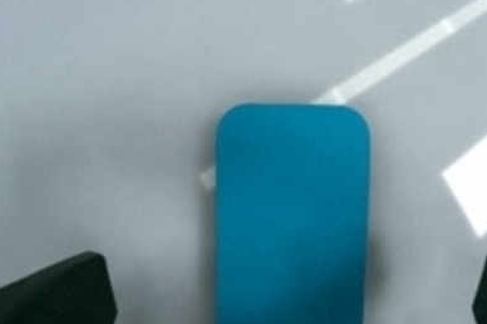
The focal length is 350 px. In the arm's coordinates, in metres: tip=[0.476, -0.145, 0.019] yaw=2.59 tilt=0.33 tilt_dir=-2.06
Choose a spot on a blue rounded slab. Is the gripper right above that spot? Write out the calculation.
Blue rounded slab: at (303, 268)
Going straight down, the gripper lands at: (296, 270)
Error right in the picture ≈ 0.002 m
Error up in the picture ≈ 0.000 m
Picture right, in the arm's axes = (cos(yaw), sin(yaw)) = (cos(2.59), sin(2.59)) = (-0.852, 0.524)
Picture up, in the arm's axes = (-sin(yaw), cos(yaw)) = (-0.524, -0.852)
Move = error right × picture right + error up × picture up = 0.002 × (-0.852, 0.524) + 0.000 × (-0.524, -0.852) = (-0.002, 0.001) m
Goal = tip + move = (0.476, -0.145) + (-0.002, 0.001) = (0.474, -0.144) m
Distance to move = √((-0.002)² + 0.001²) = 0.002 m
Lined up (within 0.02 m)? 0.002 < 0.02, so yes
